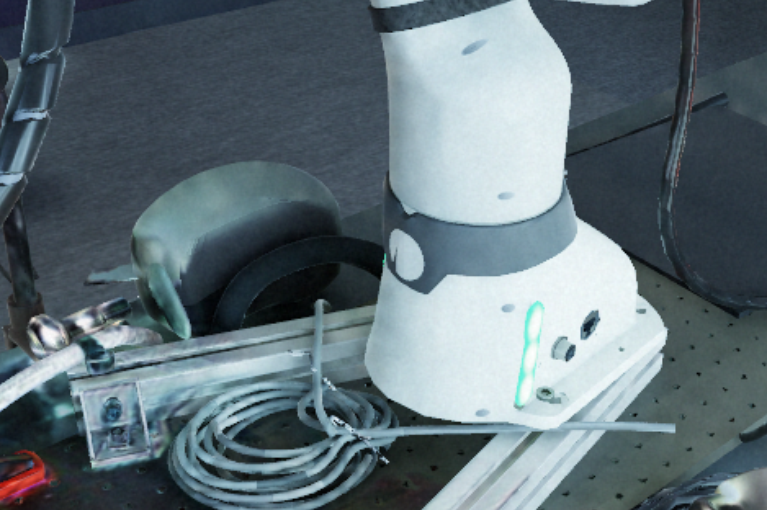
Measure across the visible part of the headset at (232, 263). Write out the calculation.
True span ~ 12.1 cm
Edges: (201, 172), (250, 315)
Apparent span = sqrt((250 - 201)**2 + (315 - 172)**2) = 151 px
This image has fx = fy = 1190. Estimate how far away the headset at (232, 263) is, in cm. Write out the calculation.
Distance from the camera = focal length * true span / apparent span = 1190 * 12.1 / 151 = 95.4 cm
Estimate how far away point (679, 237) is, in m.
1.08
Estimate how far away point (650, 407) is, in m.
0.88
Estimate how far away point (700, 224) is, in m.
1.10
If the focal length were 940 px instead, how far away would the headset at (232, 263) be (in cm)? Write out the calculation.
Distance from the camera = focal length * true span / apparent span = 940 * 12.1 / 151 = 75.3 cm
